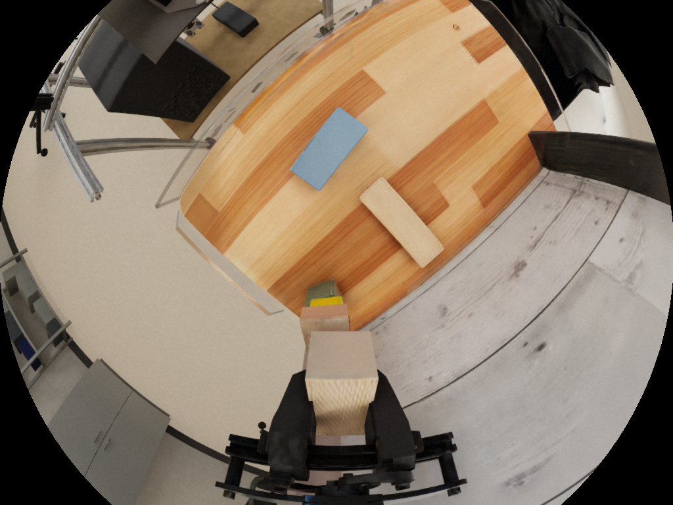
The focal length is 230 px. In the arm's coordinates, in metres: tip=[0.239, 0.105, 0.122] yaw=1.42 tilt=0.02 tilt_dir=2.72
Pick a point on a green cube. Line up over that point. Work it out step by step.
Green cube: at (313, 292)
Where the gripper would land: (339, 345)
Error right in the image ≈ -0.025 m
Error up in the image ≈ -0.015 m (measured in the arm's xy plane; from this camera angle, the point appears above the landing spot)
Image right, in the arm's axes = (cos(yaw), sin(yaw)) = (cos(1.42), sin(1.42)) = (0.150, 0.989)
Image up, in the arm's axes = (-sin(yaw), cos(yaw)) = (-0.989, 0.150)
Move = error right × image right + error up × image up = -0.025 × (0.150, 0.989) + (-0.015) × (-0.989, 0.150) = (0.011, -0.027) m
New position = tip + move = (0.239, 0.105) + (0.011, -0.027) = (0.250, 0.078) m
Length of the move = √(0.011² + (-0.027)²) = 0.029 m
Lined up before moving (within 0.02 m)? 0.029 ≥ 0.02, so no
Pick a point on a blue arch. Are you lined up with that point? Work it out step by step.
Blue arch: at (323, 150)
Where the gripper would land: (339, 345)
Error right in the image ≈ -0.012 m
Error up in the image ≈ 0.115 m
Image right, in the arm's axes = (cos(yaw), sin(yaw)) = (cos(1.42), sin(1.42)) = (0.150, 0.989)
Image up, in the arm's axes = (-sin(yaw), cos(yaw)) = (-0.989, 0.150)
Move = error right × image right + error up × image up = -0.012 × (0.150, 0.989) + 0.115 × (-0.989, 0.150) = (-0.116, 0.005) m
New position = tip + move = (0.239, 0.105) + (-0.116, 0.005) = (0.123, 0.110) m
Length of the move = √((-0.116)² + 0.005²) = 0.116 m
Lined up (within 0.02 m)? 0.116 ≥ 0.02, so no
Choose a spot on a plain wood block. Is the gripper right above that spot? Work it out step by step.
Plain wood block: at (381, 206)
Where the gripper would land: (339, 345)
Error right in the image ≈ 0.037 m
Error up in the image ≈ 0.068 m
Image right, in the arm's axes = (cos(yaw), sin(yaw)) = (cos(1.42), sin(1.42)) = (0.150, 0.989)
Image up, in the arm's axes = (-sin(yaw), cos(yaw)) = (-0.989, 0.150)
Move = error right × image right + error up × image up = 0.037 × (0.150, 0.989) + 0.068 × (-0.989, 0.150) = (-0.062, 0.047) m
New position = tip + move = (0.239, 0.105) + (-0.062, 0.047) = (0.177, 0.152) m
Length of the move = √((-0.062)² + 0.047²) = 0.078 m
Lined up (within 0.02 m)? 0.078 ≥ 0.02, so no
